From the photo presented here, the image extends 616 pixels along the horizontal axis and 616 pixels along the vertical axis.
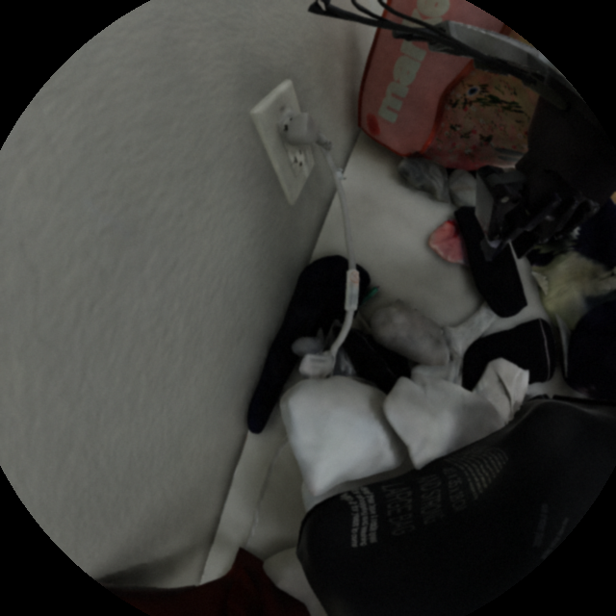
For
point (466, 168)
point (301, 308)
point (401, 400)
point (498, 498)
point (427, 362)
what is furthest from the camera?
point (466, 168)

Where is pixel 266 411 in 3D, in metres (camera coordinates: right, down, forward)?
(-0.047, 0.117, 0.250)

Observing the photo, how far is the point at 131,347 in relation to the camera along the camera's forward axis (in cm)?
10.4

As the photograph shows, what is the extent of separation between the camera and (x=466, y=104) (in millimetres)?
177

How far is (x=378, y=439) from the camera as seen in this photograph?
14.4cm

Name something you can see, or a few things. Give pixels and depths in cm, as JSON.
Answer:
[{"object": "wall socket", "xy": [289, 160], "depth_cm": 19.3}, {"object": "rolled grey sock", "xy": [429, 344], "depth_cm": 21.6}, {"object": "black sock", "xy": [538, 354], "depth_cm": 20.5}]

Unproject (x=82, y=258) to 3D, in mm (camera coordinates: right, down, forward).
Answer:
(-96, -21, 67)

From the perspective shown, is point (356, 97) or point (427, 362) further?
point (356, 97)

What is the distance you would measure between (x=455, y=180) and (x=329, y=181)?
0.204 m

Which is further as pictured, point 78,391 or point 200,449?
point 200,449

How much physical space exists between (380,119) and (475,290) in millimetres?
307

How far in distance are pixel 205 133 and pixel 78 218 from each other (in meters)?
0.088

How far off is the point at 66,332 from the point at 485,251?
0.307 m

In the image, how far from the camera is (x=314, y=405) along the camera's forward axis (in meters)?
0.160

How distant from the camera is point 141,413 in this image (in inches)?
4.52

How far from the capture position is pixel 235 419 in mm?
243

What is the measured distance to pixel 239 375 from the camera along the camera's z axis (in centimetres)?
23.1

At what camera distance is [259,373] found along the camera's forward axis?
278 mm
